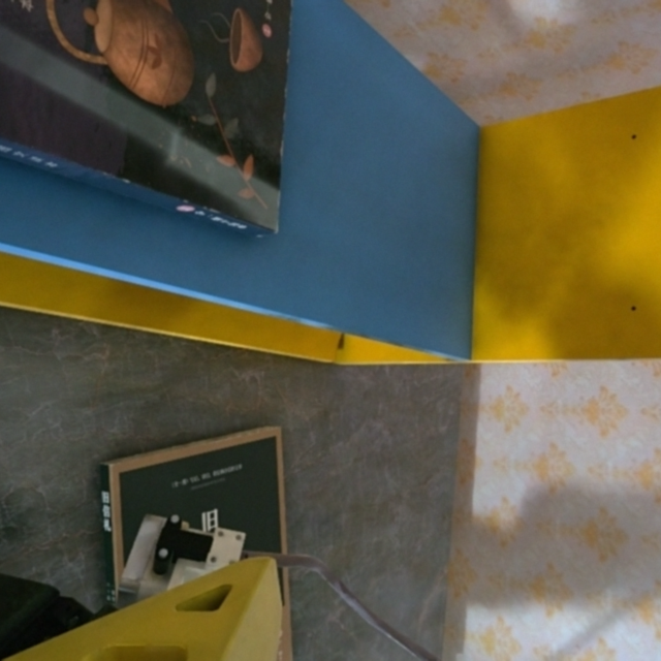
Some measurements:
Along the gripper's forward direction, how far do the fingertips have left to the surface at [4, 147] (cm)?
15.6

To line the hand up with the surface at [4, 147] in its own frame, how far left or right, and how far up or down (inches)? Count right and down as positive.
(-5.7, -0.9)

